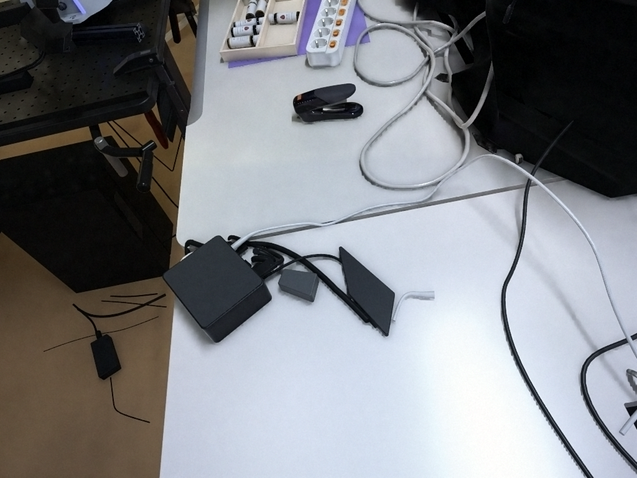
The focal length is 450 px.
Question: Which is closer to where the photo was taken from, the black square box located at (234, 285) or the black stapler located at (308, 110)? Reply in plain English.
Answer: The closer one is the black square box.

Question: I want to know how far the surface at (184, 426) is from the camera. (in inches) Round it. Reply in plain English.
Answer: The surface at (184, 426) sits about 23 inches away.

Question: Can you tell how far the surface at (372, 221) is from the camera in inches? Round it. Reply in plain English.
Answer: It's roughly 29 inches from the lens.

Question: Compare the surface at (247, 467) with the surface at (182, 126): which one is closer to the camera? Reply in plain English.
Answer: That would be the surface at (247, 467).

